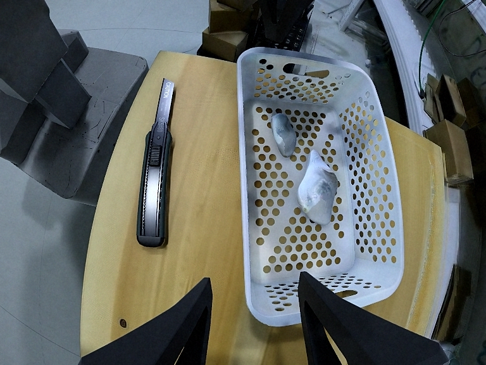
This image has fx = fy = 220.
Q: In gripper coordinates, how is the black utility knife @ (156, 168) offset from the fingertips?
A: 0.114 meters left / 0.016 meters up / 0.164 meters forward
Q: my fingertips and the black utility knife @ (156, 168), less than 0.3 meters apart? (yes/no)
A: yes
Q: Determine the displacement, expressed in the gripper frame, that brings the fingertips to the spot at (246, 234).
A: 0.004 meters left / 0.014 meters down / 0.072 meters forward
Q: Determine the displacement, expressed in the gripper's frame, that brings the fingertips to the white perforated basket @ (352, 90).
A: 0.142 meters right / 0.119 meters up / 0.216 meters forward
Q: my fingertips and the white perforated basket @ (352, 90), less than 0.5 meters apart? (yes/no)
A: yes
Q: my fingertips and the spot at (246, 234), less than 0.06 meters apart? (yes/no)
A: no
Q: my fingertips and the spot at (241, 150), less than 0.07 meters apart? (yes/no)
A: no
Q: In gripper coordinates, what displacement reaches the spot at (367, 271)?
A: 0.149 meters right / 0.099 meters down / 0.110 meters forward
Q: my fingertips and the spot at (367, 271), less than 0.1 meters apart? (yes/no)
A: no
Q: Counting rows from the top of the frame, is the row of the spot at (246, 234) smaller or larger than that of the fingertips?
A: smaller
